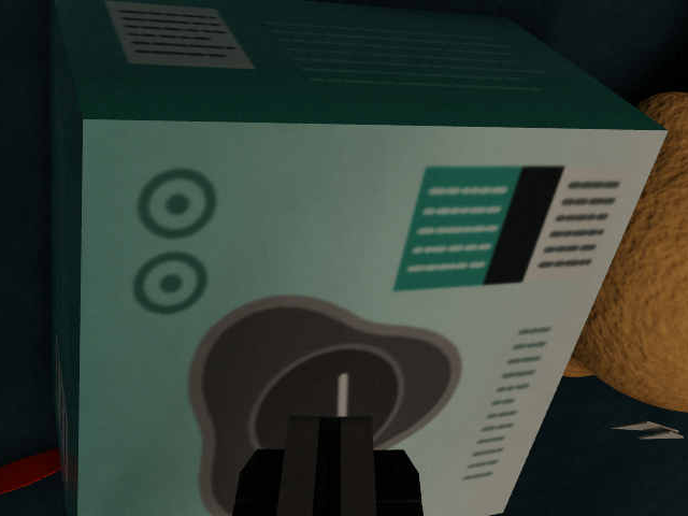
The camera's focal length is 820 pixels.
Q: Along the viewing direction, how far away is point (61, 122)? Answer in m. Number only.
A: 0.225
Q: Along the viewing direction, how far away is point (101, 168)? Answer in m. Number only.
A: 0.180
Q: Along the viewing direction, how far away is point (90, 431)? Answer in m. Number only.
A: 0.223
